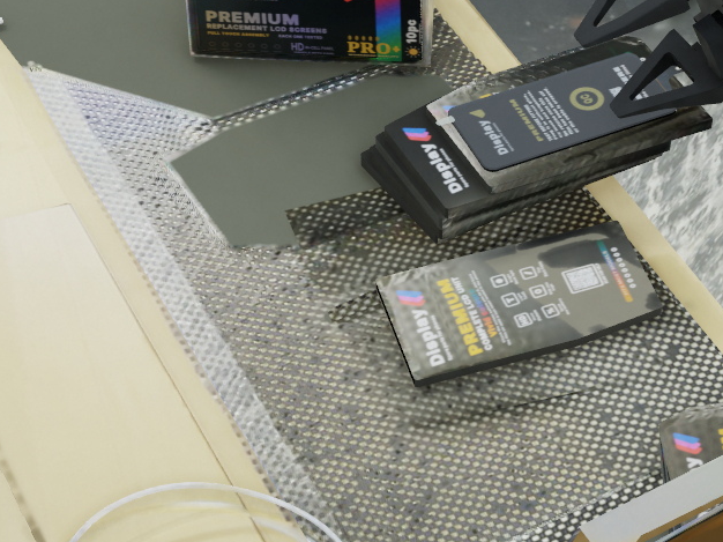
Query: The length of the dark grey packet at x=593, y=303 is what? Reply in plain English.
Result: The physical length of the dark grey packet at x=593, y=303 comes to roughly 19 cm.
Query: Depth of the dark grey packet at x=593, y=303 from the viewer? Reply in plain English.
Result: Relative to the camera, the dark grey packet at x=593, y=303 sits at a depth of 151 cm.
